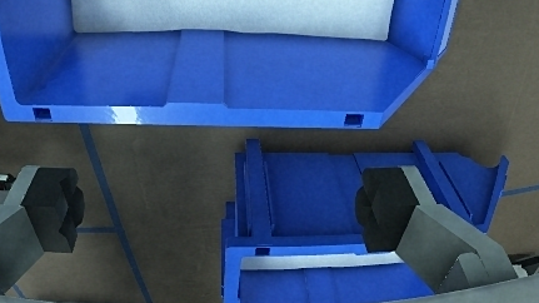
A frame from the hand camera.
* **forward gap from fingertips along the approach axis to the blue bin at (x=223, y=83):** 13.9 cm.
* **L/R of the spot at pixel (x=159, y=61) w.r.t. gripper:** Left.
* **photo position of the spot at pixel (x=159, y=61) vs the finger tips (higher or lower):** Higher.
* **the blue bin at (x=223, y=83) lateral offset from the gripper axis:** Right by 0.3 cm.
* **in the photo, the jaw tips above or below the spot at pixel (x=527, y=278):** Above.
